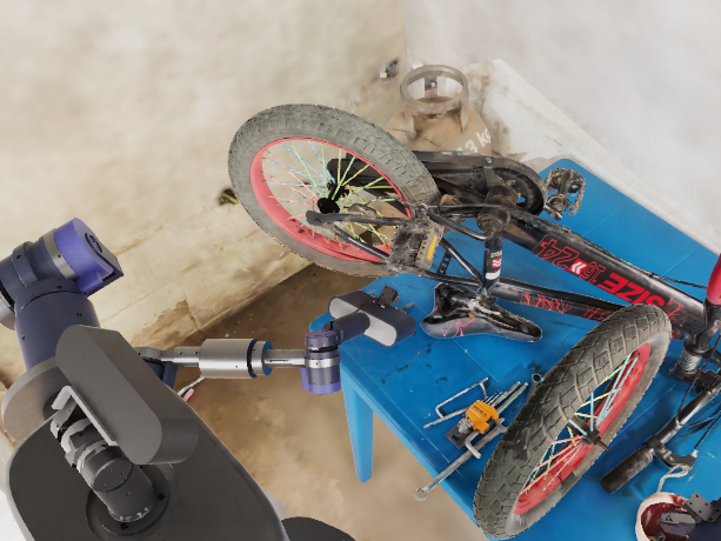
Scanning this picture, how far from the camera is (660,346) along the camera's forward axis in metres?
1.152

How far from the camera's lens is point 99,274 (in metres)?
1.012

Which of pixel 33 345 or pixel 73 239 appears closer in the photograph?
pixel 33 345

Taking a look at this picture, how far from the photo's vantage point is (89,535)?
0.690m

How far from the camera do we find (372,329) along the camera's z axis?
1.405 m

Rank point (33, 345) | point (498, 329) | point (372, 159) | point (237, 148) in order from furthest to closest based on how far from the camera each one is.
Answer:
1. point (498, 329)
2. point (237, 148)
3. point (372, 159)
4. point (33, 345)

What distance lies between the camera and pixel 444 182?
4.321 feet

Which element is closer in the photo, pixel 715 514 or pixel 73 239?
pixel 73 239

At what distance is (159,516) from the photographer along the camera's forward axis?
0.699m

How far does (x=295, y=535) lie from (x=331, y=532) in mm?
80

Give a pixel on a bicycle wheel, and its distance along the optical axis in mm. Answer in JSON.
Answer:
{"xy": [640, 355], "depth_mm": 1181}

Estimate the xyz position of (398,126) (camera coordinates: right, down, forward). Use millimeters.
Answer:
(98, -377, 1914)

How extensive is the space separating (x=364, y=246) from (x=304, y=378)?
0.272 meters

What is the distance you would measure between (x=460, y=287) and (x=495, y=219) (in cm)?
35.6

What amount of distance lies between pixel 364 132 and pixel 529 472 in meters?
0.595

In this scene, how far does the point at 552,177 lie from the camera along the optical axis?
53.95 inches

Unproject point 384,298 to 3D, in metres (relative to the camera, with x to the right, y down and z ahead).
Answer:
(0.047, 0.055, 1.465)

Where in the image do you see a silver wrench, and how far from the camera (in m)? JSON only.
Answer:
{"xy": [458, 461], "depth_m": 1.353}

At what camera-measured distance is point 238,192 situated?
1464 millimetres
